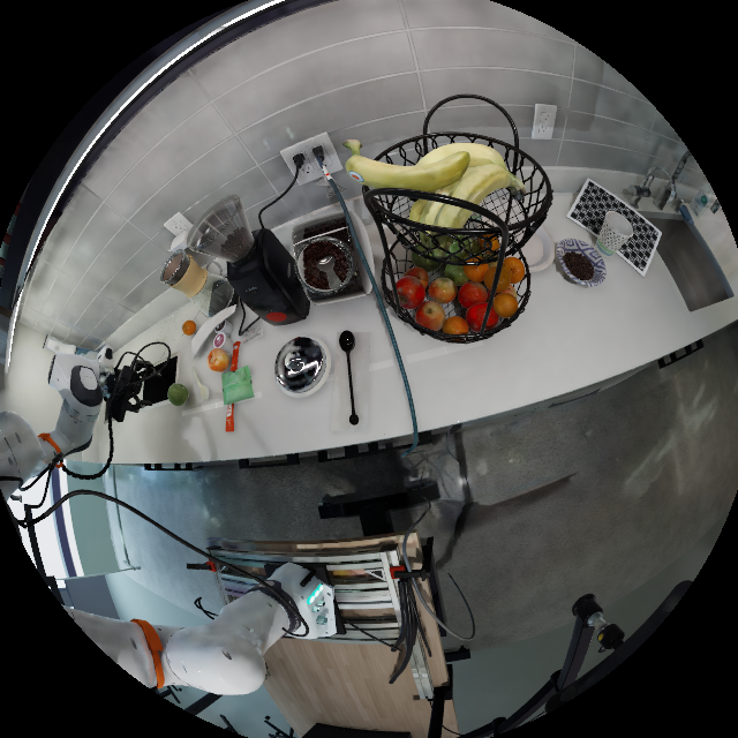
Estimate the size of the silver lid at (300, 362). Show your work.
Physical size ~ 12.5 cm
Edges: (287, 389), (312, 340)
Size in the image = sqrt((312 - 287)**2 + (389 - 340)**2) = 55 px
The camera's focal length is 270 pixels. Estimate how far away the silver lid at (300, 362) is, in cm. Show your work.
Distance from the camera = focal length * physical size / size in the image = 270 * 12.5 / 55 = 61.4 cm
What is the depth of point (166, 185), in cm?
41.0
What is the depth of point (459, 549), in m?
1.114
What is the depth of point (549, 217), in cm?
56.9
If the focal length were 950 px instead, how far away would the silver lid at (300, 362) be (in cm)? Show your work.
Distance from the camera = focal length * physical size / size in the image = 950 * 12.5 / 55 = 215.9 cm
